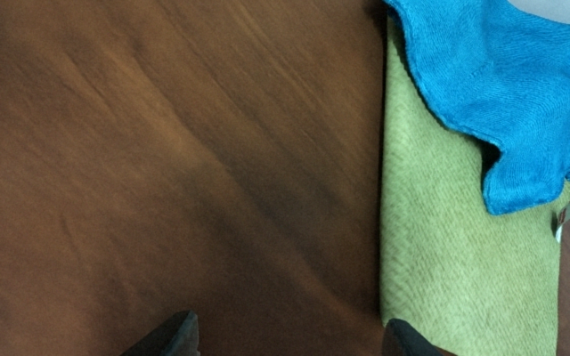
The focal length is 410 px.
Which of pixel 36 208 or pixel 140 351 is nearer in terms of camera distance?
pixel 140 351

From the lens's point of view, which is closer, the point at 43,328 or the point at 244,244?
the point at 43,328

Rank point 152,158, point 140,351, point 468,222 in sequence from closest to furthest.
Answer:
point 140,351 < point 152,158 < point 468,222

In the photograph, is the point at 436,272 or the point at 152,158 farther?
the point at 436,272

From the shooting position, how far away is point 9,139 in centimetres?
12.7

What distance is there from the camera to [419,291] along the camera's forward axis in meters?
0.19

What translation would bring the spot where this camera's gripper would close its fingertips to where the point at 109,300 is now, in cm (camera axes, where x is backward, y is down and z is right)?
(-4.6, 0.6, -5.9)

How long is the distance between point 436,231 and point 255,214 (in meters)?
0.10

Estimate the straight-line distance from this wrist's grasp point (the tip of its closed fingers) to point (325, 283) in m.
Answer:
0.10

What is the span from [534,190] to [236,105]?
209 millimetres

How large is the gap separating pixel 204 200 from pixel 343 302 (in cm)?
8.2

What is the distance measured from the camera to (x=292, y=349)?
16.9 centimetres

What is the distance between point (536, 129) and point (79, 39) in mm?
252

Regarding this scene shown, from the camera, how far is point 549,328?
274 mm

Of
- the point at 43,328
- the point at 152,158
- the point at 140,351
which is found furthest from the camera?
the point at 152,158

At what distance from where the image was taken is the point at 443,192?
22.4 centimetres

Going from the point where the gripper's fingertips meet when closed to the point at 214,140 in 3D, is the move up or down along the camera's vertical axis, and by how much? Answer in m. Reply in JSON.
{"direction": "up", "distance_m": 0.050}

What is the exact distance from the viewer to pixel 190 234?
0.15 m

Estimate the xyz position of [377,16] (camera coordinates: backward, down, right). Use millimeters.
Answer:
(-253, -101, 57)

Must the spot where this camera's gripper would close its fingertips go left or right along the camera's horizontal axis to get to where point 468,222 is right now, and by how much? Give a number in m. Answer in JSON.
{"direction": "right", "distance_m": 0.103}

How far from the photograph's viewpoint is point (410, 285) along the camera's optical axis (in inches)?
7.32

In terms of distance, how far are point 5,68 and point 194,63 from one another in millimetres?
67

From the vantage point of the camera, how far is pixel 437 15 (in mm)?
226

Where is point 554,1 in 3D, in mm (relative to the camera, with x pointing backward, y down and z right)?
(-356, -155, 236)

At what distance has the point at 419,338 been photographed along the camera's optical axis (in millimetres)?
77

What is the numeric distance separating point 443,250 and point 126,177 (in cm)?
15.9

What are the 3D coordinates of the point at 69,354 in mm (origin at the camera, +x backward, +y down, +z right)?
(-124, 54, -66)
